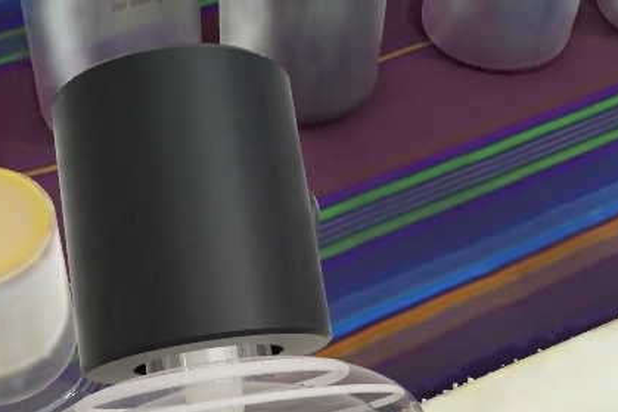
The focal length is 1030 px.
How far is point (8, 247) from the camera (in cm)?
18.7
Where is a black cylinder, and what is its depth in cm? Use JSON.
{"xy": [201, 118], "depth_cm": 10.5}
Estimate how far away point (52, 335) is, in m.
0.202
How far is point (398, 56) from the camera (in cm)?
36.1
